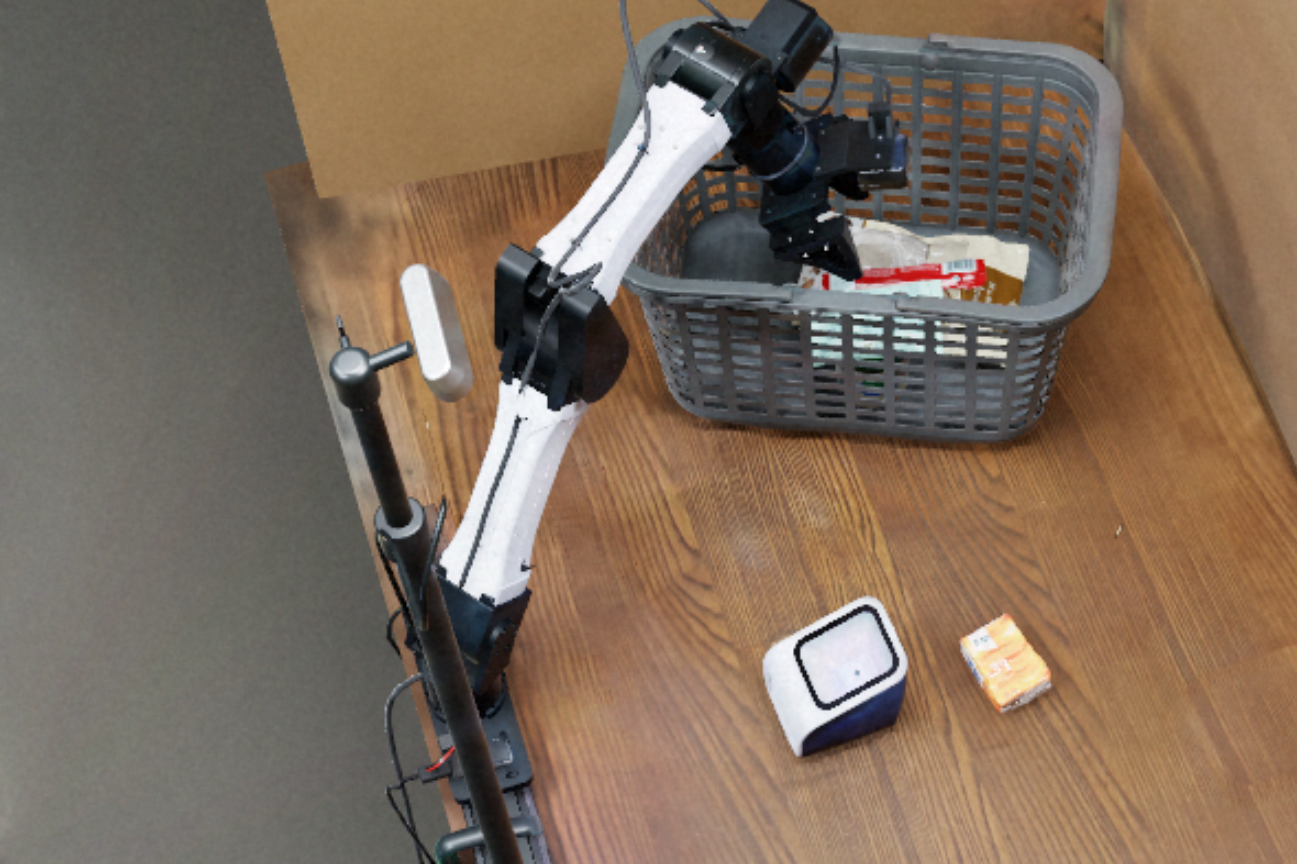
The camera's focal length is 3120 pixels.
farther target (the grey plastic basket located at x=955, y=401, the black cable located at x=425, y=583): the grey plastic basket
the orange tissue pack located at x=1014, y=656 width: 0.2 ft
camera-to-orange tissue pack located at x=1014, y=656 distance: 8.9 ft
